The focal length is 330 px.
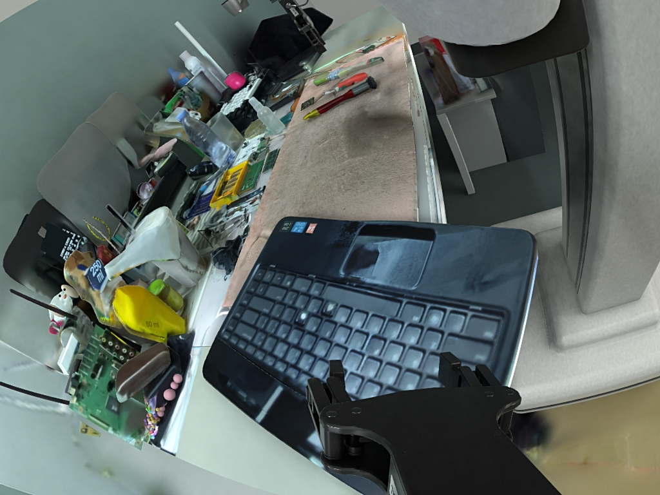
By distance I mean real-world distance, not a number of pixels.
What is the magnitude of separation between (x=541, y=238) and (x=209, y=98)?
1035 mm

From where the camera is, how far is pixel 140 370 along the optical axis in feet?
1.29

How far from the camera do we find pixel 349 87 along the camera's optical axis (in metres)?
0.66

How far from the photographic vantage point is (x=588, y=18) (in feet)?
0.53

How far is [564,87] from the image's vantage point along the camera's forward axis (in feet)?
0.96

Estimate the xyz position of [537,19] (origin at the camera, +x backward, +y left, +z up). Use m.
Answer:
(-0.142, -0.133, 0.146)

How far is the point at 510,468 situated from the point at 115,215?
1.909 feet

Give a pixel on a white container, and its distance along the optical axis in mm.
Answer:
(153, 237), 455 mm

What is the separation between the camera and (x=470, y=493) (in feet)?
0.22

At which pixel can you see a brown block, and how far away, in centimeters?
[143, 370], 39.4 centimeters

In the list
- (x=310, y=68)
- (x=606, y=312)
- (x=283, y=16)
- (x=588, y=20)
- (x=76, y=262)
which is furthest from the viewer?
(x=283, y=16)

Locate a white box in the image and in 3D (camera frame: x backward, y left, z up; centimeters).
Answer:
(69, 355), at (-38.8, 42.1, -17.4)

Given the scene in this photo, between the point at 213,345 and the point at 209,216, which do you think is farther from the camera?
the point at 209,216

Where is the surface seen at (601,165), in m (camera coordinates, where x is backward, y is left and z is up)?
(-0.272, -0.308, 0.093)

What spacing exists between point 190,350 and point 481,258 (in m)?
0.43

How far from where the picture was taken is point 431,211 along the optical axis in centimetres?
35.3

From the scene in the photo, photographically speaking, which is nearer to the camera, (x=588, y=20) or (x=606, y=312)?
(x=588, y=20)

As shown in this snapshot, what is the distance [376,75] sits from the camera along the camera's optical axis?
62.8 centimetres

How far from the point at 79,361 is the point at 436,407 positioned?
59.8cm

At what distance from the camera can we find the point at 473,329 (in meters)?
0.23
